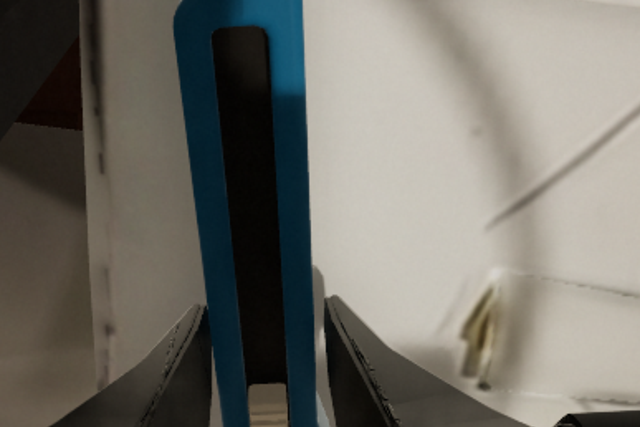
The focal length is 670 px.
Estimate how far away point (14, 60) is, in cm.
31.4
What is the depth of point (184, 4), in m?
0.100
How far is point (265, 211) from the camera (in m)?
0.123
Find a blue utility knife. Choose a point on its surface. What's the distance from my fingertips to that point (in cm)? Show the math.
Where the fingertips would meet: pixel (262, 293), depth ~ 14.2 cm
Blue utility knife: pixel (224, 88), depth ~ 11.1 cm
Ahead = object depth - fingertip depth = 11.1 - 14.2 = -3.1 cm
Right of the fingertips ~ -0.6 cm
Down from the fingertips ~ -4.0 cm
Straight-line distance = sqrt(ahead**2 + right**2 + down**2) = sqrt((-3.1)**2 + (-0.6)**2 + (-4.0)**2) = 5.1 cm
